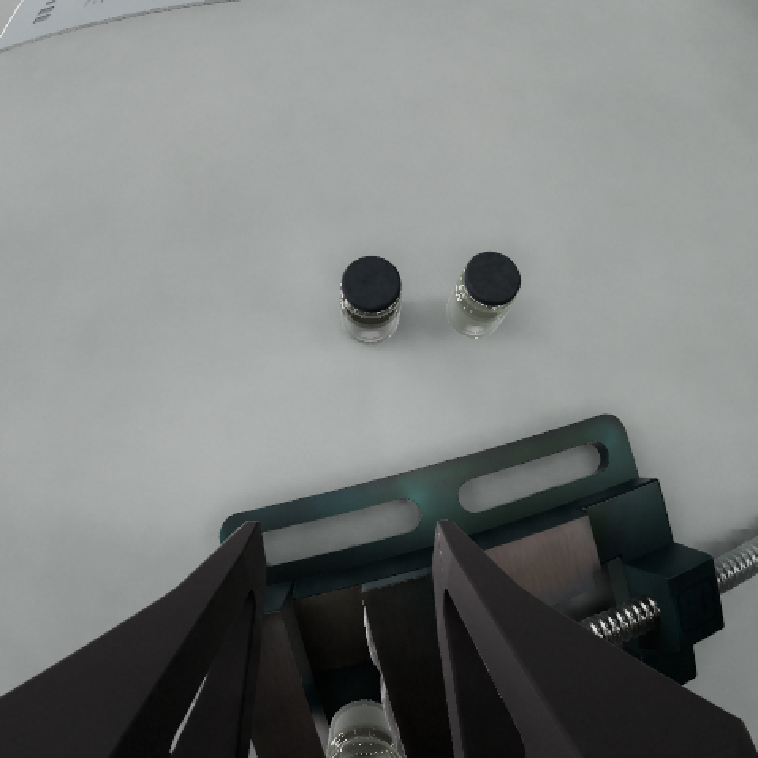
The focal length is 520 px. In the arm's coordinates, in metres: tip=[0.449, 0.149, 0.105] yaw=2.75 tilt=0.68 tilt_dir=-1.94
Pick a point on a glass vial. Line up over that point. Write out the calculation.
Glass vial: pixel (363, 322)
Spot straight below the gripper: (354, 527)
Gap right in the image ≈ 0.004 m
Gap up in the image ≈ 0.067 m
Image right, in the arm's axes = (cos(yaw), sin(yaw)) = (cos(2.75), sin(2.75)) = (-0.924, 0.382)
Image up, in the arm's axes = (-sin(yaw), cos(yaw)) = (-0.382, -0.924)
Move = gap right × image right + gap up × image up = 0.004 × (-0.924, 0.382) + 0.067 × (-0.382, -0.924) = (-0.029, -0.060) m
Target = tip + move = (0.449, 0.149) + (-0.029, -0.060) = (0.420, 0.089) m
Distance to move = √((-0.029)² + (-0.060)²) = 0.067 m
Lined up to begin with (within 0.02 m)? 0.067 ≥ 0.02, so no
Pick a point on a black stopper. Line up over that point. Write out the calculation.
Black stopper: pixel (492, 272)
Spot straight below the gripper: (354, 527)
Gap right in the image ≈ 0.046 m
Gap up in the image ≈ 0.080 m
Image right, in the arm's axes = (cos(yaw), sin(yaw)) = (cos(2.75), sin(2.75)) = (-0.924, 0.382)
Image up, in the arm's axes = (-sin(yaw), cos(yaw)) = (-0.382, -0.924)
Move = gap right × image right + gap up × image up = 0.046 × (-0.924, 0.382) + 0.080 × (-0.382, -0.924) = (-0.073, -0.056) m
Target = tip + move = (0.449, 0.149) + (-0.073, -0.056) = (0.376, 0.093) m
Distance to move = √((-0.073)² + (-0.056)²) = 0.092 m
Lined up to begin with (within 0.02 m)? 0.092 ≥ 0.02, so no
